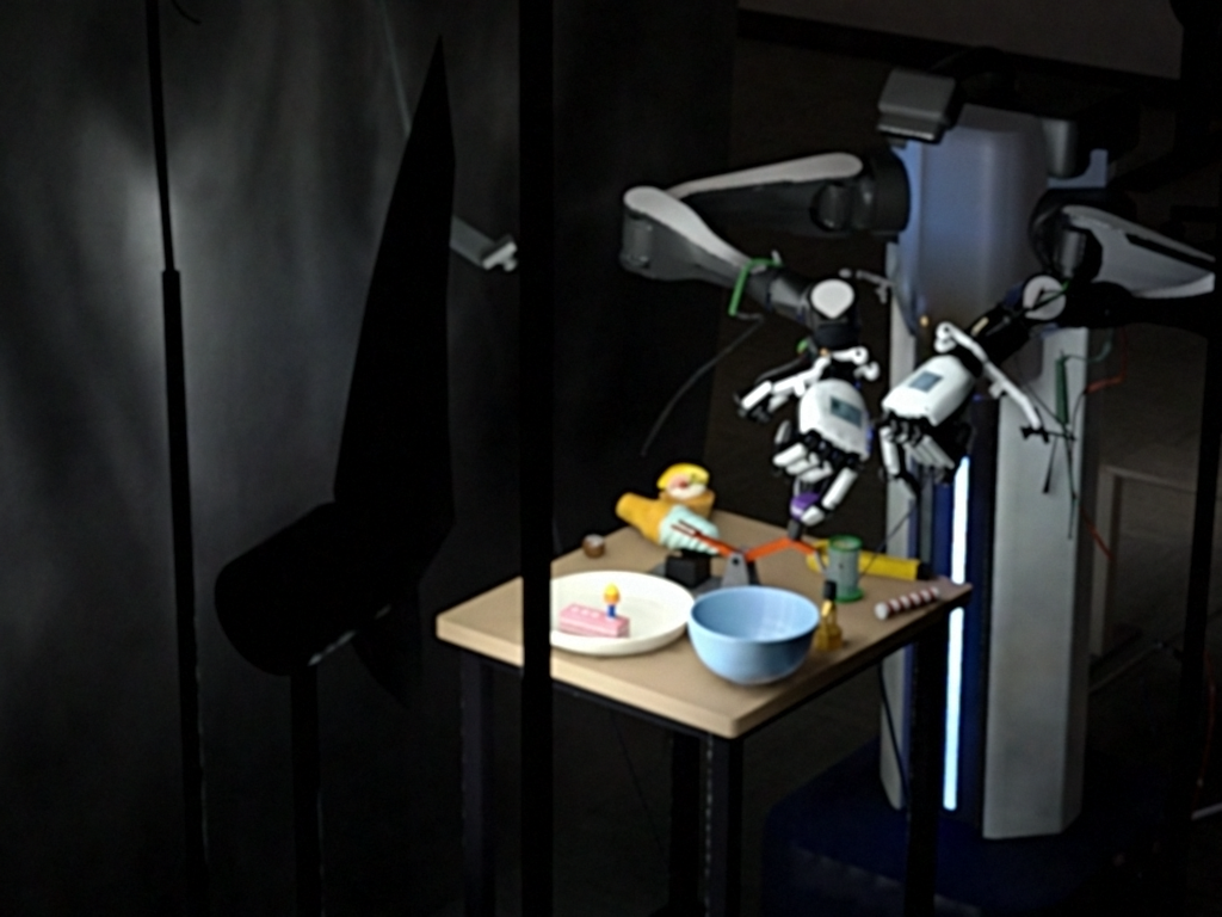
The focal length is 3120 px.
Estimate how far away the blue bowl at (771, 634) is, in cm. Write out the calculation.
True size ≈ 13.7 cm
Opposite edges: (692, 636), (815, 636)
Size in pixels = 815 − 692 = 123 px
Depth = focal length × true size ÷ size in pixels = 3120 × 13.7 ÷ 123 = 347.5 cm
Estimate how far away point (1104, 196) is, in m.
3.88
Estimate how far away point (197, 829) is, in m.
3.39
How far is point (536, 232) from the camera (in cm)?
207.6
